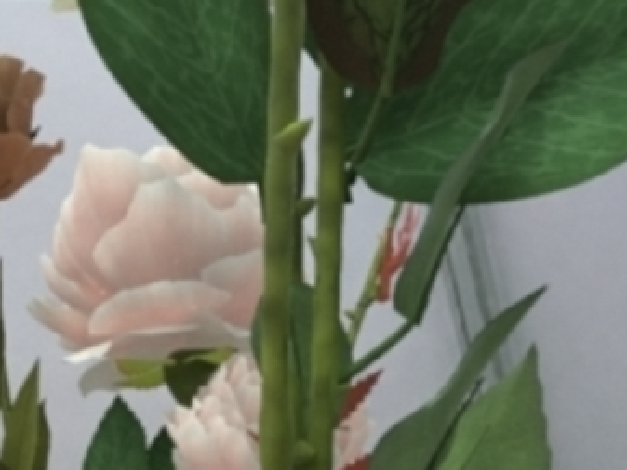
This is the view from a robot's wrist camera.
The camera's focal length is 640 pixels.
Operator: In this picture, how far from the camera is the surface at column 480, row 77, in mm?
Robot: About 82 millimetres from the camera.
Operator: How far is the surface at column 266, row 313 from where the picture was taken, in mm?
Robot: The depth is 70 millimetres.
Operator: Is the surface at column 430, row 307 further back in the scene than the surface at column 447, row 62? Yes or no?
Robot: Yes
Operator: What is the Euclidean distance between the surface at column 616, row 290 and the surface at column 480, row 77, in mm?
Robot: I'd say 379 millimetres.
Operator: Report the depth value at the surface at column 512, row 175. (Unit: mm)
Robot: I'd estimate 79 millimetres.
